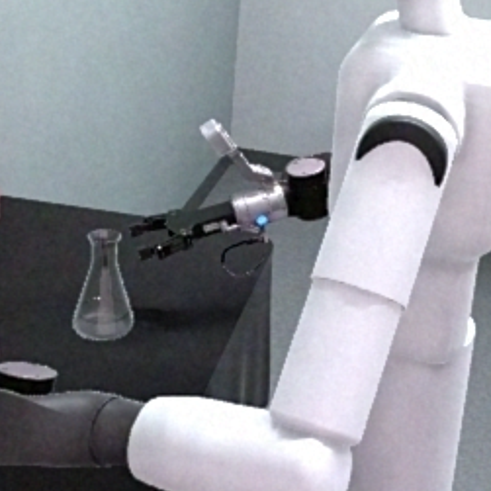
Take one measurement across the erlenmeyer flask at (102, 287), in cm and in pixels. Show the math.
Real span ≈ 15.7 cm
Opposite edges: (102, 229), (102, 339)
Span in pixels = 339 − 229 = 110 px
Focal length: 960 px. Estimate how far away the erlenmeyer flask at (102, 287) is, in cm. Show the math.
Depth = focal length × real span ÷ span in pixels = 960 × 15.7 ÷ 110 = 137.0 cm
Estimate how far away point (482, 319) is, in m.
3.142
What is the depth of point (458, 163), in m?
0.994
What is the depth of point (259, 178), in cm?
139.9
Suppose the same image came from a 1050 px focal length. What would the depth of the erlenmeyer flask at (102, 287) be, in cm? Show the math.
Depth = focal length × real span ÷ span in pixels = 1050 × 15.7 ÷ 110 = 149.9 cm
